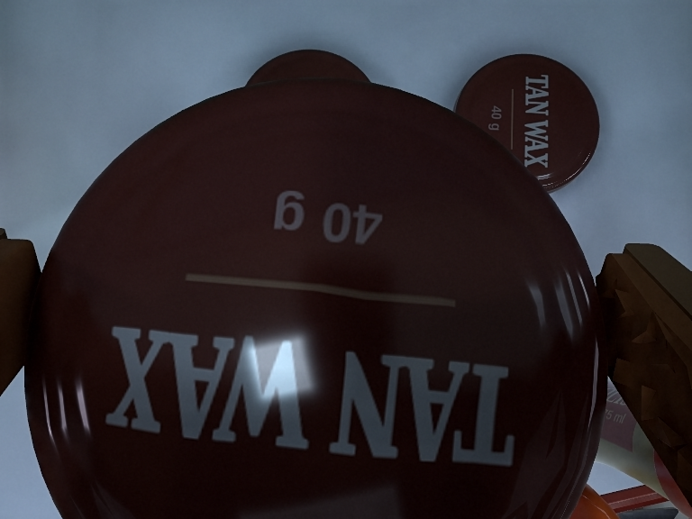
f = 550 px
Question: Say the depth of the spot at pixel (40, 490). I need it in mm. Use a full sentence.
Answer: The distance from the camera to the spot at pixel (40, 490) is 237 mm.

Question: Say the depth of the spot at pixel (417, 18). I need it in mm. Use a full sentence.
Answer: The distance from the camera to the spot at pixel (417, 18) is 269 mm.

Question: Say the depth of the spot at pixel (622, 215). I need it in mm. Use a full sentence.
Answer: The distance from the camera to the spot at pixel (622, 215) is 257 mm.

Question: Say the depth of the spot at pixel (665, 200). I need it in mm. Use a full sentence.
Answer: The distance from the camera to the spot at pixel (665, 200) is 258 mm.

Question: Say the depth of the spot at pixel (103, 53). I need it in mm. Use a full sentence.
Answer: The distance from the camera to the spot at pixel (103, 53) is 264 mm.

